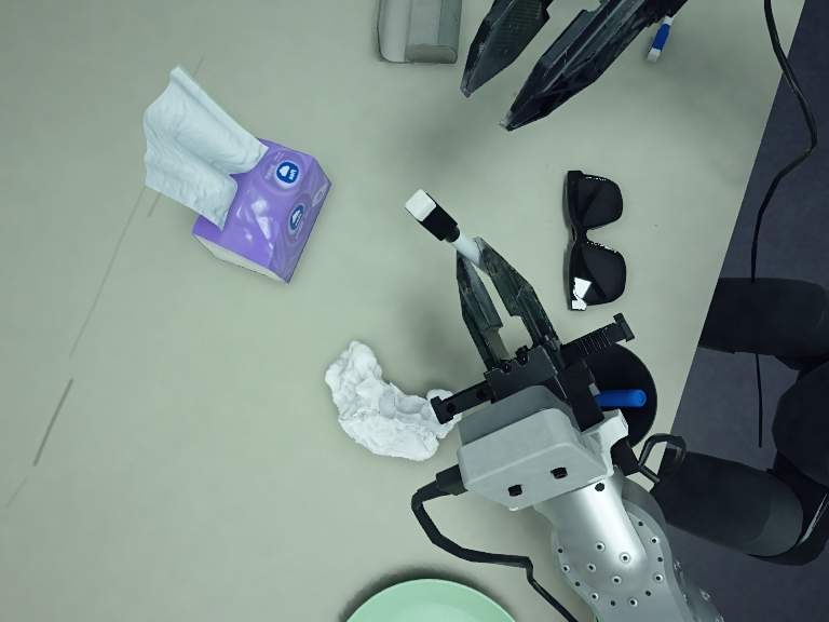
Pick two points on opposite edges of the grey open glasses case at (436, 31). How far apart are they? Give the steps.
Real size: about 5.3 cm
Edge pixels: (410, 29), (459, 33)
Size in pixels = sqrt((459 - 410)^2 + (33 - 29)^2) = 49 px
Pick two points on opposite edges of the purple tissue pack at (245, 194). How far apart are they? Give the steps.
Real size: about 17.7 cm
Edge pixels: (143, 123), (308, 237)
Size in pixels = sqrt((308 - 143)^2 + (237 - 123)^2) = 201 px
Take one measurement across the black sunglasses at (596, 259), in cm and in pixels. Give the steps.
Real size: about 13.3 cm
Edge pixels: (594, 176), (598, 305)
Size in pixels = sqrt((598 - 594)^2 + (305 - 176)^2) = 129 px
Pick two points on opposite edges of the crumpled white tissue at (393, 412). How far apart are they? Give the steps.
Real size: about 12.5 cm
Edge pixels: (326, 375), (440, 438)
Size in pixels = sqrt((440 - 326)^2 + (438 - 375)^2) = 130 px
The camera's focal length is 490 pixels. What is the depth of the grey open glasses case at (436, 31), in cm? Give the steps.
Depth = focal length * real size / size in pixels = 490 * 5.3 / 49 = 53.0 cm
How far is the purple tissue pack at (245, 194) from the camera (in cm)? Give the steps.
Depth = focal length * real size / size in pixels = 490 * 17.7 / 201 = 43.1 cm
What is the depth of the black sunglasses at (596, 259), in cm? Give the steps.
Depth = focal length * real size / size in pixels = 490 * 13.3 / 129 = 50.5 cm
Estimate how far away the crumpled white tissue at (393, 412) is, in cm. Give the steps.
Depth = focal length * real size / size in pixels = 490 * 12.5 / 130 = 47.1 cm
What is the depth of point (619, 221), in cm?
49.5
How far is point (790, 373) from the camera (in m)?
1.180
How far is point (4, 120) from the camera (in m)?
0.589
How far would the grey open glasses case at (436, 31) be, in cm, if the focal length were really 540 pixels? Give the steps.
Depth = focal length * real size / size in pixels = 540 * 5.3 / 49 = 58.4 cm
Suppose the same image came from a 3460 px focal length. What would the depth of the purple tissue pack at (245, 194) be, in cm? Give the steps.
Depth = focal length * real size / size in pixels = 3460 * 17.7 / 201 = 304.7 cm
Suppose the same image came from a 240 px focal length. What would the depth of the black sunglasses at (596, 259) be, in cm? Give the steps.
Depth = focal length * real size / size in pixels = 240 * 13.3 / 129 = 24.7 cm
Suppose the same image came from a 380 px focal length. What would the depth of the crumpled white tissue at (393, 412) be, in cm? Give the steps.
Depth = focal length * real size / size in pixels = 380 * 12.5 / 130 = 36.5 cm
